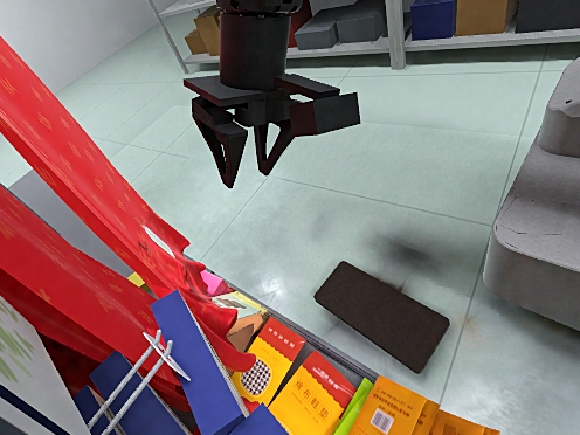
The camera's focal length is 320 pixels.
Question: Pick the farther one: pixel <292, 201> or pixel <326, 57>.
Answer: Pixel <326, 57> is the more distant one.

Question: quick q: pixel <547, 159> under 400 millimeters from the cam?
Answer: Nope

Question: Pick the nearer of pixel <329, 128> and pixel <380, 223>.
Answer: Pixel <329, 128>, I think.

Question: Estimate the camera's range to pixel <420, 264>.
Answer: The depth is 974 millimeters.

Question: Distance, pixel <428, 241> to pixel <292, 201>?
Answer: Close to 472 millimeters.

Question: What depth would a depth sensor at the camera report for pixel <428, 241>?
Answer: About 1012 millimeters from the camera.

